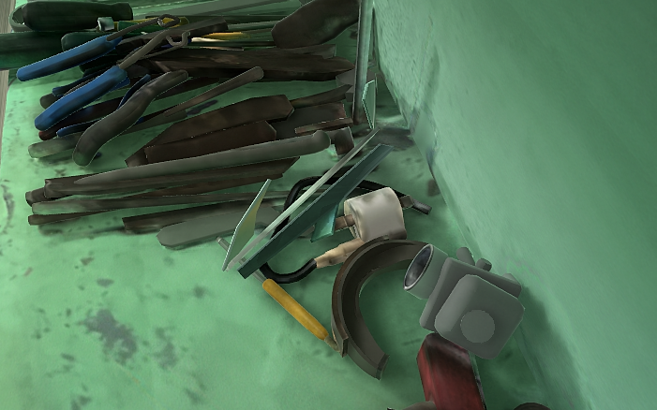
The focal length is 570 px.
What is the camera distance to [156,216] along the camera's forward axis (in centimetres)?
47.8

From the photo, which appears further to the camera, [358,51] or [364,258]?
[358,51]

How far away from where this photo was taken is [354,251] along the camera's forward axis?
430 mm

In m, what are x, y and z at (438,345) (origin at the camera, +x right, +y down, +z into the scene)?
(0.072, 0.093, 0.376)

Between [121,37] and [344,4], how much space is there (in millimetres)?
221

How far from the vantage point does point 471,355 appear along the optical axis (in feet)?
1.33

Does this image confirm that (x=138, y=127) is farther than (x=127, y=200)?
Yes

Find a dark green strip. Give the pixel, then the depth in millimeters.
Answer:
[321,215], 464 millimeters

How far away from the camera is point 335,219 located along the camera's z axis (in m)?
0.46

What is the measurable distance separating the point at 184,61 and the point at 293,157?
5.78 inches

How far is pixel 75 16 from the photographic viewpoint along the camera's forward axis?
0.57m

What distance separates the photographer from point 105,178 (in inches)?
18.47

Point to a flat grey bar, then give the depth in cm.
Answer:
(187, 228), 47.2 cm

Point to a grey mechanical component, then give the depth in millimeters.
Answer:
[476, 315], 351 millimeters

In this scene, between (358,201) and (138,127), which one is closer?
(358,201)

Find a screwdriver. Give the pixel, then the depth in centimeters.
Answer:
(68, 20), 57.3 centimeters

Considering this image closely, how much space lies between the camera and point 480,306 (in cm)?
35.2

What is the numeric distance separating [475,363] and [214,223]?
23.4 cm

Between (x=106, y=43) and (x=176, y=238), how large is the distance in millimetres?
211

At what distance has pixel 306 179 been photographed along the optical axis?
0.49 metres

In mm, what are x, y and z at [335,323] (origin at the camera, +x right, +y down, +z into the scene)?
(5, 82, 394)
